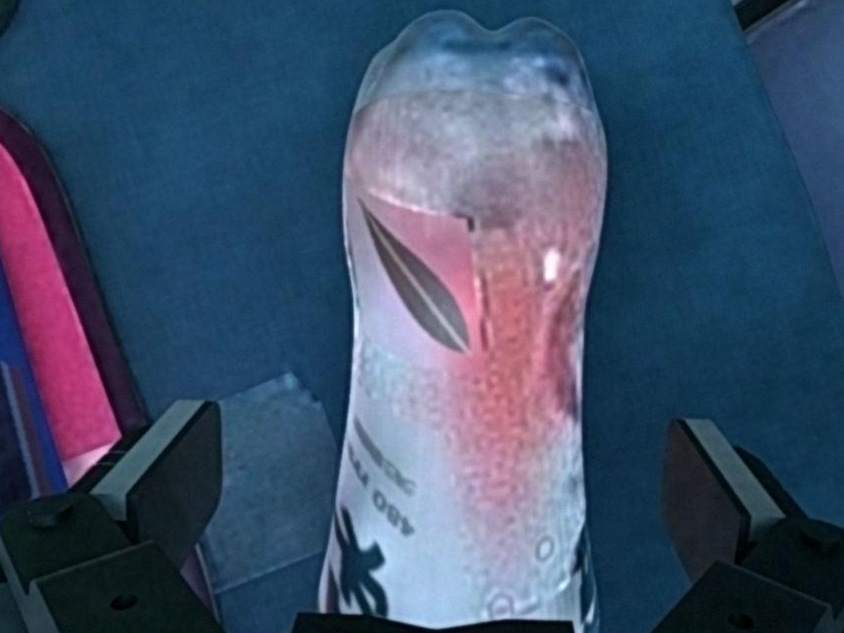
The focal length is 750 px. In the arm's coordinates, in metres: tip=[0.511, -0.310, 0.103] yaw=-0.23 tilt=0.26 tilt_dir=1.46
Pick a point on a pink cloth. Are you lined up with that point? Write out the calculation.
Pink cloth: at (86, 379)
Where the gripper would land: (446, 433)
Error right in the picture ≈ -0.107 m
Error up in the picture ≈ 0.002 m
Picture right, in the arm's axes = (cos(yaw), sin(yaw)) = (cos(-0.23), sin(-0.23)) = (0.974, -0.228)
Picture up, in the arm's axes = (-sin(yaw), cos(yaw)) = (0.228, 0.974)
Move = error right · picture right + error up · picture up = -0.107 · (0.974, -0.228) + 0.002 · (0.228, 0.974) = (-0.104, 0.026) m
New position = tip + move = (0.511, -0.310) + (-0.104, 0.026) = (0.407, -0.284) m
Distance to move = √((-0.104)² + 0.026²) = 0.107 m
Lined up (within 0.02 m)? 0.107 ≥ 0.02, so no
